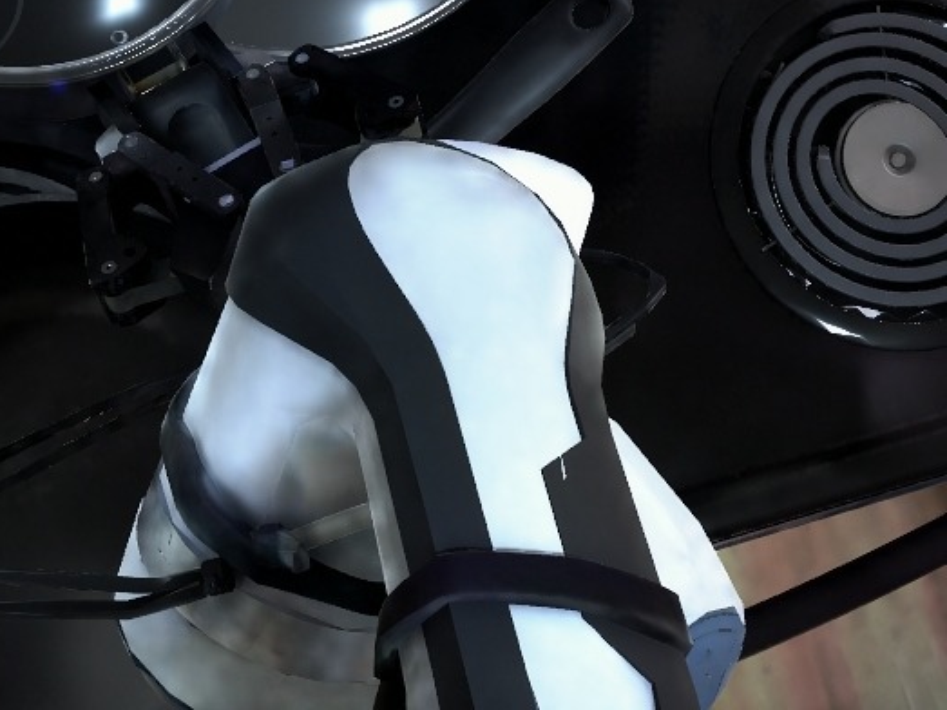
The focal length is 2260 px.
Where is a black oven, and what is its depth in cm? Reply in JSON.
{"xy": [832, 604], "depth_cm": 113.7}
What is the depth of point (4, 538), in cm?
101.8
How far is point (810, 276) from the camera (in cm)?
110.6
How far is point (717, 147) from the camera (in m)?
1.09
